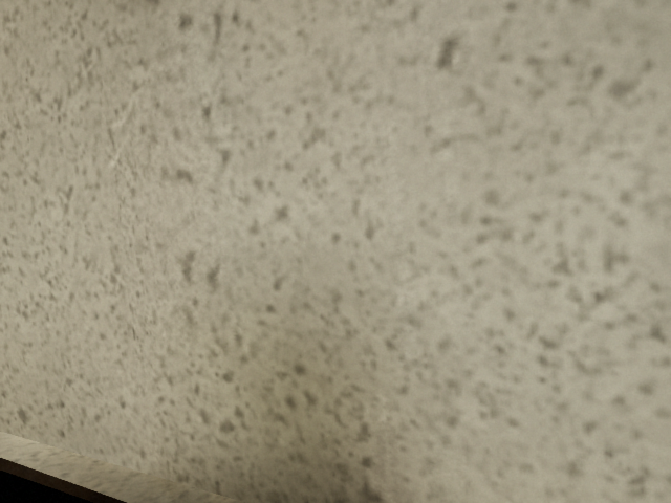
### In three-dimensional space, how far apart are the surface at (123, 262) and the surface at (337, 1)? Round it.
The distance is about 20 centimeters.

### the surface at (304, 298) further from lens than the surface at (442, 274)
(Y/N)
Y.

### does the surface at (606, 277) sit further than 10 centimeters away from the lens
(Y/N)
Y.

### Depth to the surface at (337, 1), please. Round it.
It's about 27 centimeters away.

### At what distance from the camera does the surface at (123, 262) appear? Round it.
About 37 centimeters.

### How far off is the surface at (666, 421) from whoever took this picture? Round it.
It's 22 centimeters away.

